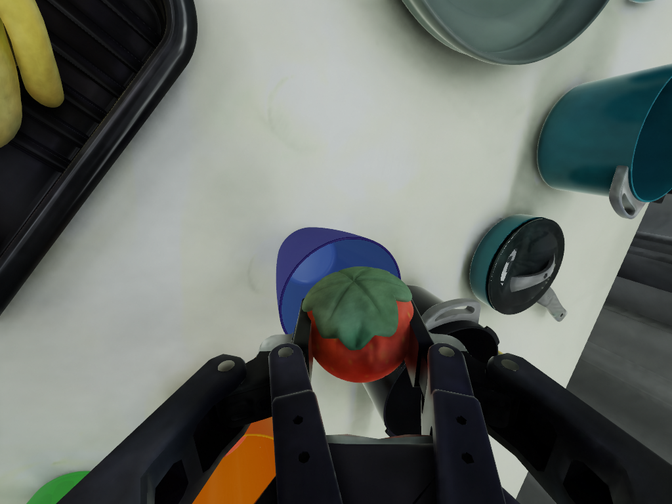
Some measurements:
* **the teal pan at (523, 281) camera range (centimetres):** 28.4
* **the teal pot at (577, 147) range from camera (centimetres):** 25.1
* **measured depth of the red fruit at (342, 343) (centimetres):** 10.5
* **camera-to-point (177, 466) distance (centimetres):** 7.2
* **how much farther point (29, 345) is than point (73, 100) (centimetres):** 3.1
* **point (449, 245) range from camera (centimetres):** 28.7
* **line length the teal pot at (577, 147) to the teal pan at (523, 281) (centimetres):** 13.4
